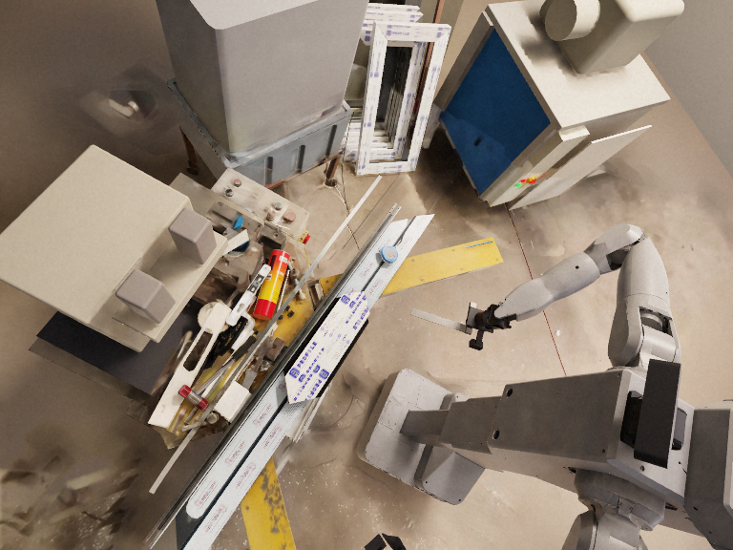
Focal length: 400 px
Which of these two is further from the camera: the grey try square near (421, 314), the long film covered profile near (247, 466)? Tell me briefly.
The grey try square.

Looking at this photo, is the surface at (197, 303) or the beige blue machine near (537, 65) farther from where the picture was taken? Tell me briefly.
It's the beige blue machine near (537, 65).

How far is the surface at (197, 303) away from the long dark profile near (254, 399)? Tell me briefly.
~0.37 meters

